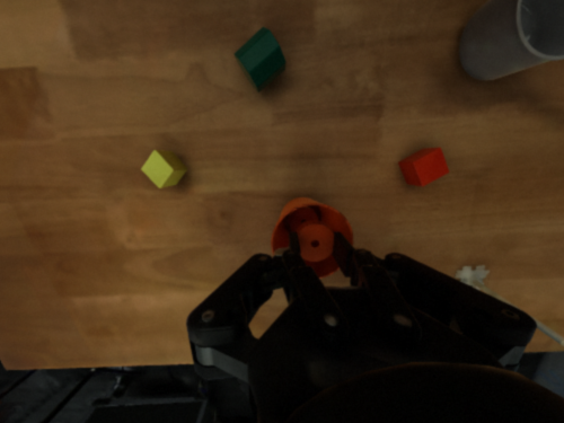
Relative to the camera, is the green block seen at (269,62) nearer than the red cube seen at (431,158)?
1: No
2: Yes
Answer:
2
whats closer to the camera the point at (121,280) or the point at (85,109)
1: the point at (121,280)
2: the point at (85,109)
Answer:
2
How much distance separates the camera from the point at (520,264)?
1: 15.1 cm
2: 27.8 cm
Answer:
2
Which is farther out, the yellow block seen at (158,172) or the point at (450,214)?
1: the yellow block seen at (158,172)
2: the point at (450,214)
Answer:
2
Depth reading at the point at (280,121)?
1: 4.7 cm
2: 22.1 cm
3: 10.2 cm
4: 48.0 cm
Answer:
2
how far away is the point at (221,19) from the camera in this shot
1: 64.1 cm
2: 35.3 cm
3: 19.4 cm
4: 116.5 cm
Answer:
3
